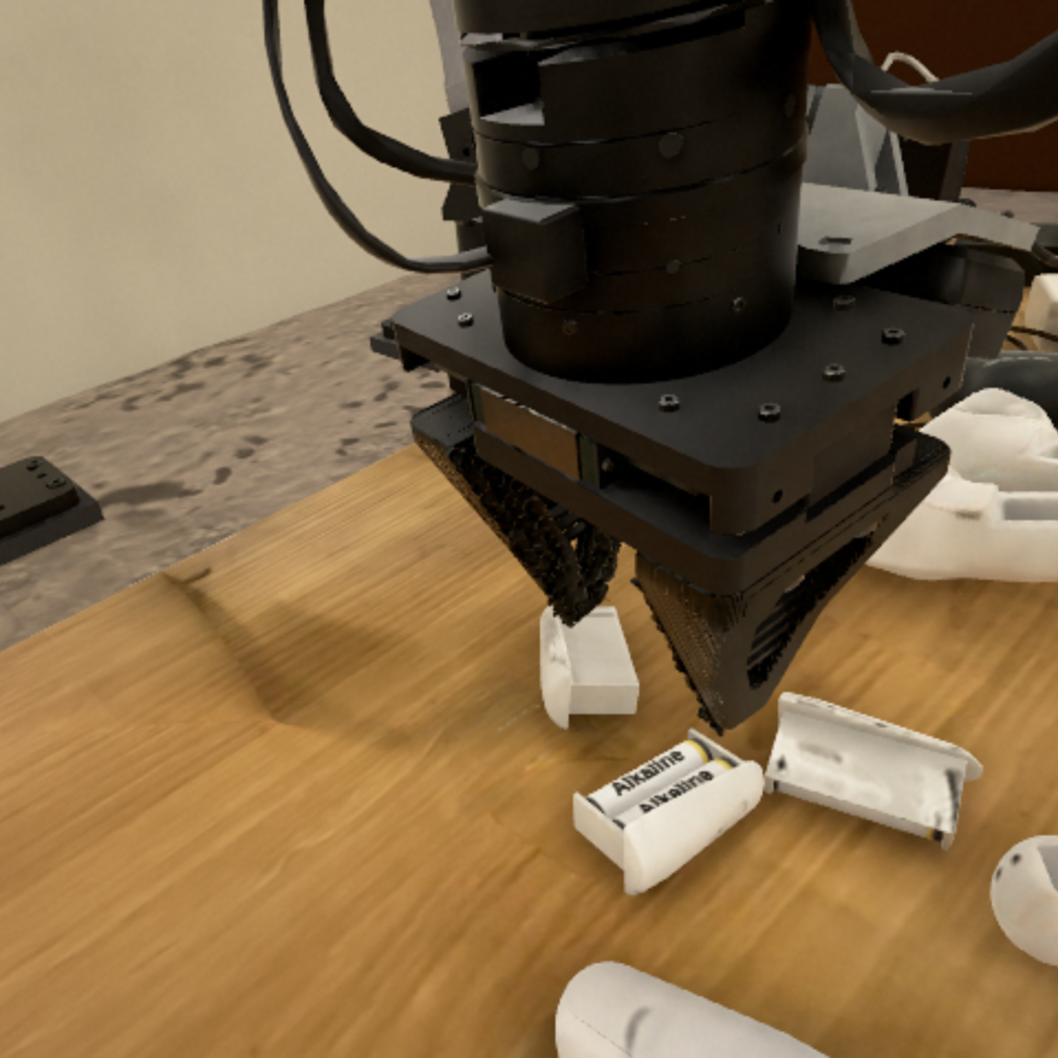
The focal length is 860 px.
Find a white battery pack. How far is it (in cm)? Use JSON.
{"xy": [684, 821], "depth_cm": 23.9}
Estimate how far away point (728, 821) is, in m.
0.249
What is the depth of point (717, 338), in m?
0.150
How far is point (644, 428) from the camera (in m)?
0.143
